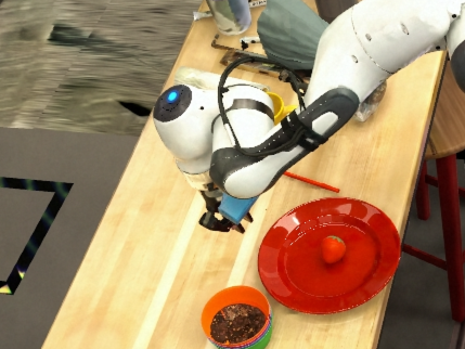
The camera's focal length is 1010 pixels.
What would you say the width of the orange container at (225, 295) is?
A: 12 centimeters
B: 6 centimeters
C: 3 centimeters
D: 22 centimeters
A
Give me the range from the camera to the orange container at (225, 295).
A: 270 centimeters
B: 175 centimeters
B
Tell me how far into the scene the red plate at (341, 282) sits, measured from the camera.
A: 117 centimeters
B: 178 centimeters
B
